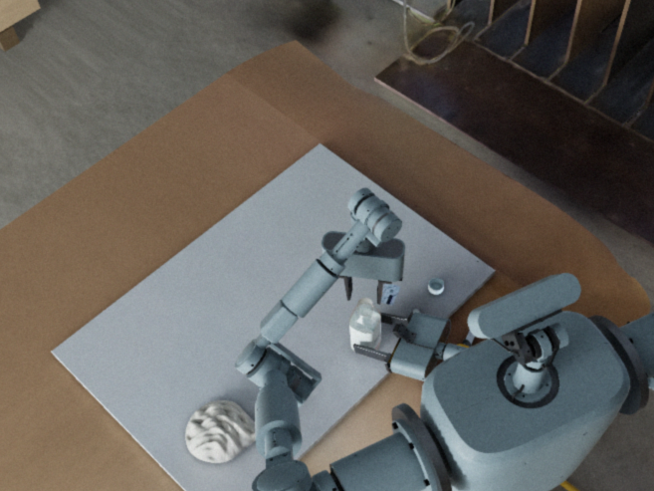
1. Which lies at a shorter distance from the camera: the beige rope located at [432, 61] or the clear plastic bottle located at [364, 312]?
the clear plastic bottle
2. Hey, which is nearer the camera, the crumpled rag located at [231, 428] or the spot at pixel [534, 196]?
the crumpled rag located at [231, 428]
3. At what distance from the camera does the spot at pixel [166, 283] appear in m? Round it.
2.2 meters
